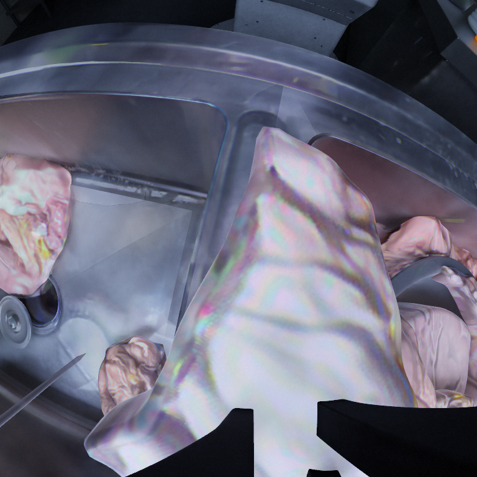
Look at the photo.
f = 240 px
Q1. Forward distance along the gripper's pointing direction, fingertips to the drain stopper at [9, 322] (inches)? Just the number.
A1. 7.0

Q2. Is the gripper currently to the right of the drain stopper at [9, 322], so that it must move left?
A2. Yes

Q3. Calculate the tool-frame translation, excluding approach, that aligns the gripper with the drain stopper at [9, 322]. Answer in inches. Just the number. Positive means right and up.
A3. -14.4, -2.4

